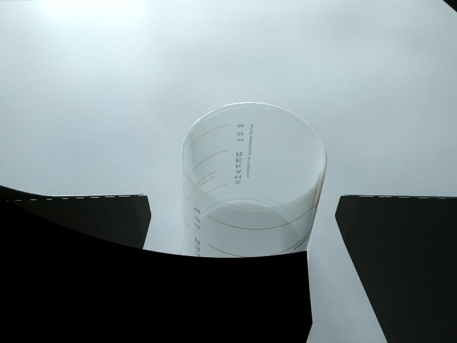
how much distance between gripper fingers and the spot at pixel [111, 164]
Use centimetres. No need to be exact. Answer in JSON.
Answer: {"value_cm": 20}
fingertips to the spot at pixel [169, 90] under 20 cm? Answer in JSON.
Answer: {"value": false}
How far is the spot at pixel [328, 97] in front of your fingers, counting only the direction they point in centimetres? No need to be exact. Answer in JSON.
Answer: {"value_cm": 24}
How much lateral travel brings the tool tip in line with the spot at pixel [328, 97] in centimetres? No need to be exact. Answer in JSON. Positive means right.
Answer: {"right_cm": 11}
